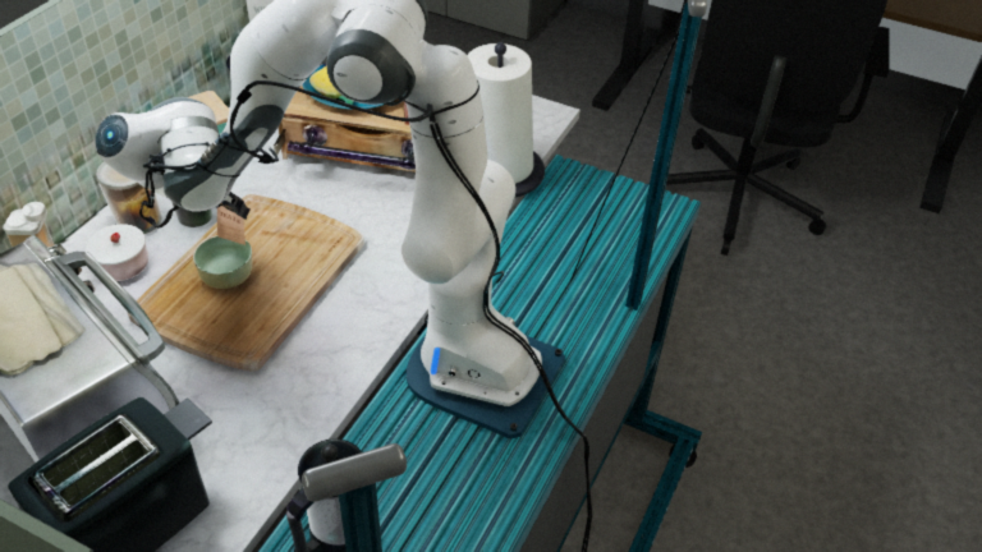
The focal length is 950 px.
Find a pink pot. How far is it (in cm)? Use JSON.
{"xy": [128, 272], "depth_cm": 188.4}
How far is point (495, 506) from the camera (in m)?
1.575
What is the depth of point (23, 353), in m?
1.485
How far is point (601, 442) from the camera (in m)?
2.025
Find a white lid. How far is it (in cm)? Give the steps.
Pixel: (106, 239)
Edge pixels: (85, 244), (144, 244)
Size in pixels = 144 - 85 = 59 px
Physical size ~ 11.4 cm
Depth = focal length * physical size / size in pixels = 950 * 11.4 / 59 = 183.6 cm
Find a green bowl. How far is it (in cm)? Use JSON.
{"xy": [211, 257], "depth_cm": 190.6}
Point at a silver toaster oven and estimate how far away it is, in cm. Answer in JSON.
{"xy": [76, 394], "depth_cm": 144.7}
